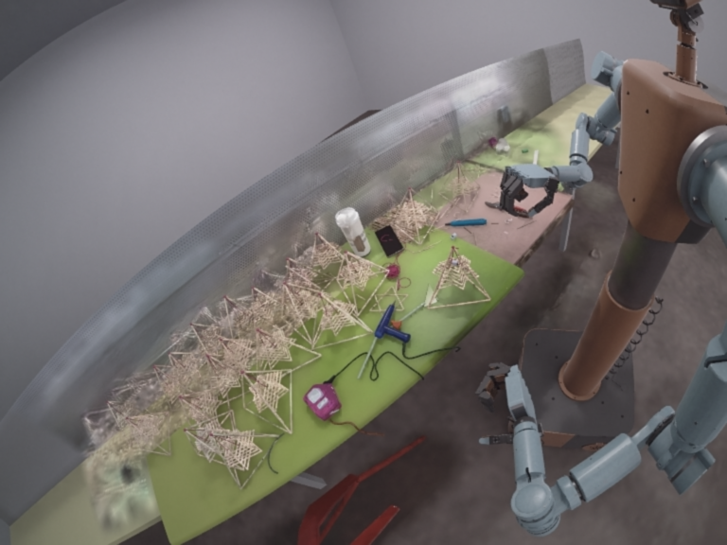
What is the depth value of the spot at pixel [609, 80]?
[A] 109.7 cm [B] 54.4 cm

[B]

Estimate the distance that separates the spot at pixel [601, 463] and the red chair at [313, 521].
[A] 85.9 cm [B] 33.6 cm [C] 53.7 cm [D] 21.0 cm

[A]

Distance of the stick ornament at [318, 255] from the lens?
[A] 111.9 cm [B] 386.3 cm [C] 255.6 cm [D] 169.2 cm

[A]

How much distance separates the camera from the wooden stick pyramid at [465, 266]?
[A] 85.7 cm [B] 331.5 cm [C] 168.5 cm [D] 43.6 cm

[A]

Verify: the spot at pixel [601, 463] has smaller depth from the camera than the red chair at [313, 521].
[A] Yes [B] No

[A]

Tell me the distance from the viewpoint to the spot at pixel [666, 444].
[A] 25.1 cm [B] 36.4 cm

[A]

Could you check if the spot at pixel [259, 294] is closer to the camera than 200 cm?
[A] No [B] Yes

[B]

